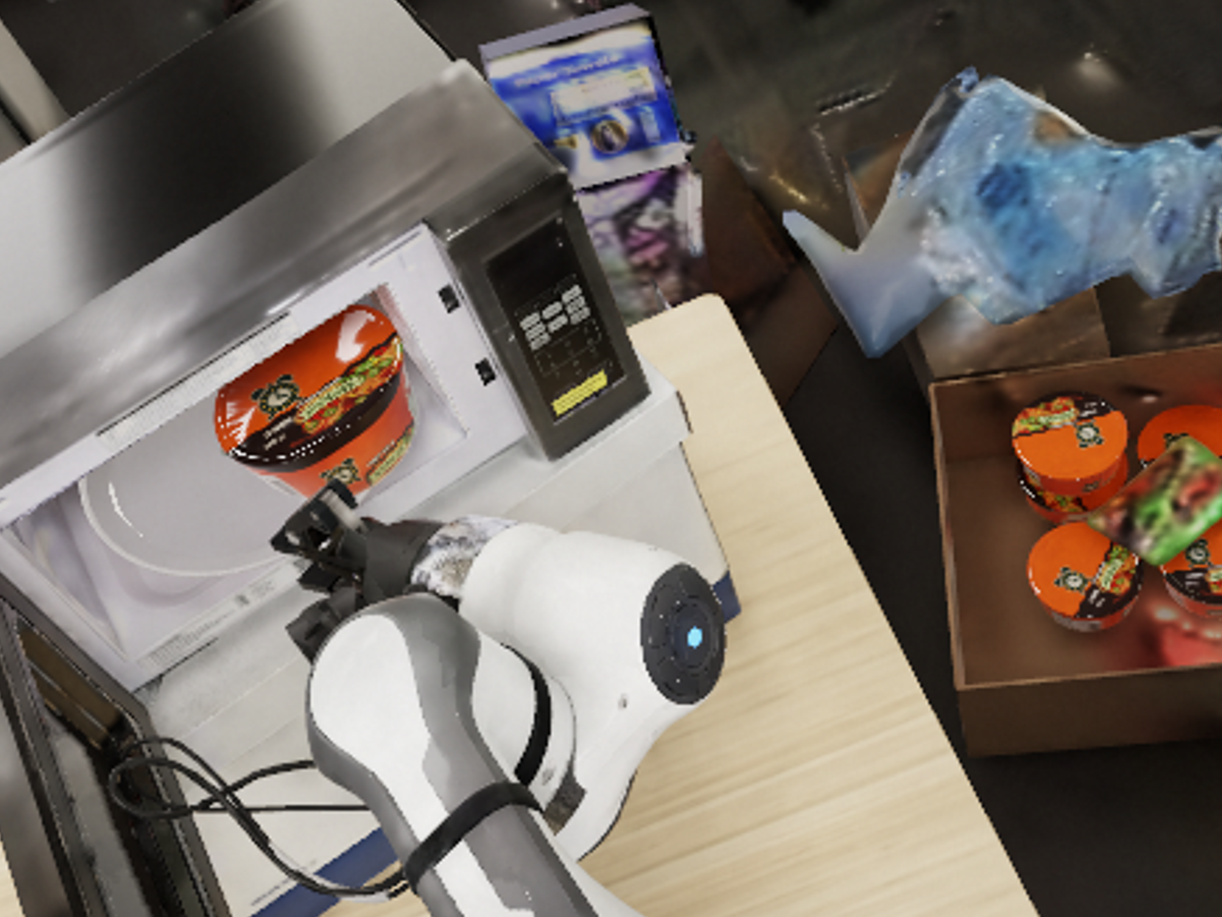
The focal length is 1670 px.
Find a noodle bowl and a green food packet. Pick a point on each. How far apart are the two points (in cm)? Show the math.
Noodle bowl: pixel (1212, 571), depth: about 205.6 cm
Green food packet: pixel (1161, 513), depth: about 209.6 cm
Offset in the image plane: about 8.4 cm
Depth offset = 209.6 - 205.6 = 4.0 cm
Total distance = sqrt(offset in the image plane^2 + depth offset^2) = sqrt(8.4^2 + 4.0^2) = 9.3 cm
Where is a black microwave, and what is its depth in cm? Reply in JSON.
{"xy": [426, 171], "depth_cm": 102.0}
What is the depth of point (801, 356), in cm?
253.7
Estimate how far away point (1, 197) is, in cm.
113.4
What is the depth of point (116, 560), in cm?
120.3
